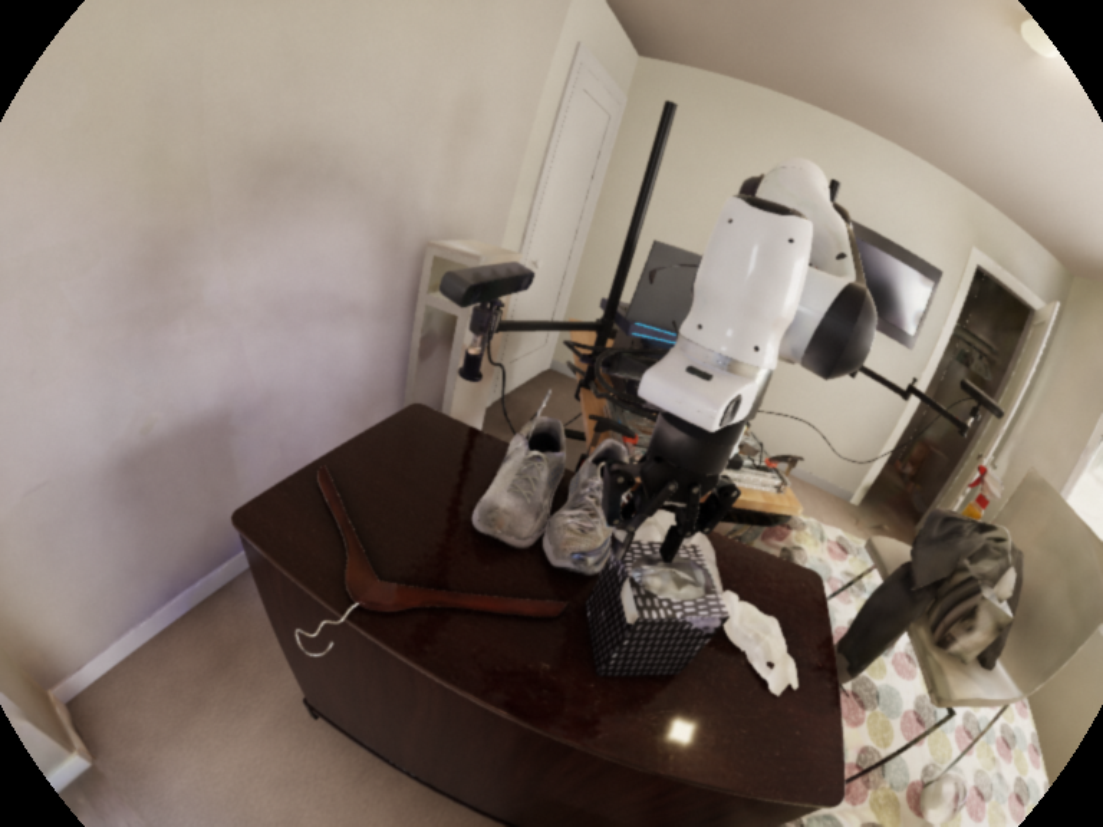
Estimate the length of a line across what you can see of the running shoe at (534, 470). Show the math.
Real size ≈ 9.7 cm
Endpoints: (505, 455), (558, 483)
Size in pixels = sqrt((558 - 505)^2 + (483 - 455)^2) = 60 px
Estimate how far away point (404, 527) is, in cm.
57.6
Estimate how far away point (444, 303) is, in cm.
147.5
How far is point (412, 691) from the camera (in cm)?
45.0
